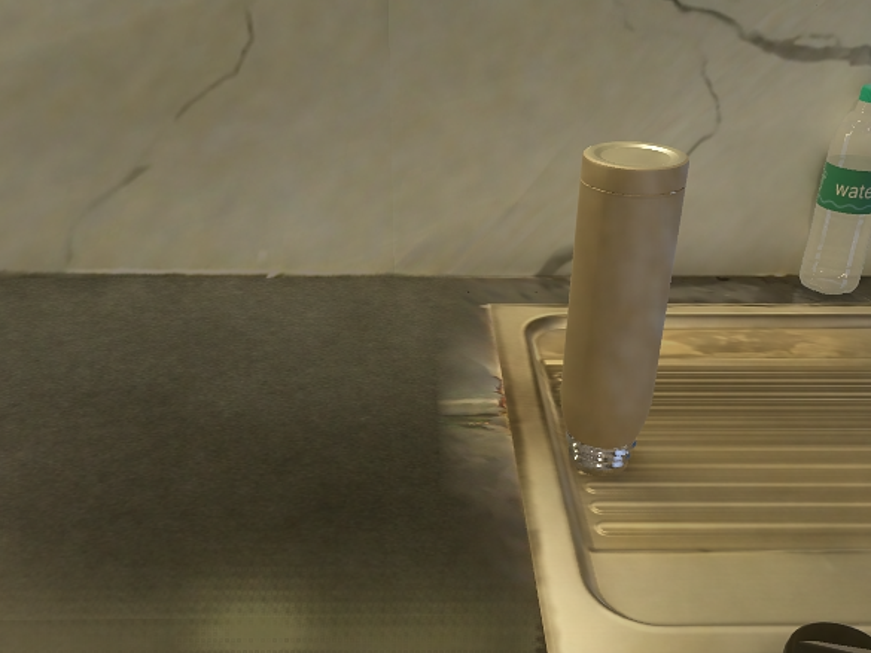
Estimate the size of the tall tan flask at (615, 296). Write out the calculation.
Actual size ≈ 23.8 cm
Opposite edges: (590, 474), (638, 141)
Size in pixels = sqrt((638 - 590)^2 + (474 - 141)^2) = 336 px
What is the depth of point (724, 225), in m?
0.899
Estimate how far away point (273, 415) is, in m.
0.681
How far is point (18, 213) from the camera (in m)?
0.883
